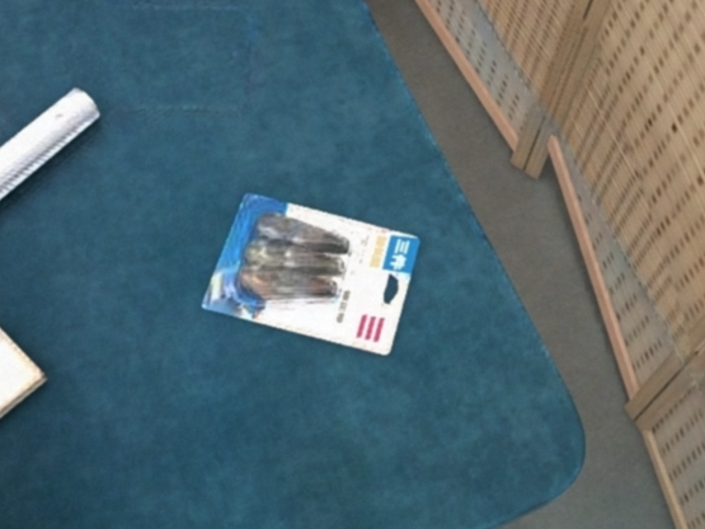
How far into the scene is the white roll at pixel (x=61, y=130), counting from the camera? 90.3 cm.
How far into the scene is point (x=27, y=508), counting from the camera? 75.8 cm.
How far into the scene is point (x=399, y=118), counting from the camera? 97.0 cm.
How far into the scene is point (x=496, y=70), counting from the camera? 180.3 cm.
How far into the scene is point (x=187, y=253), counting from the camera? 88.0 cm.
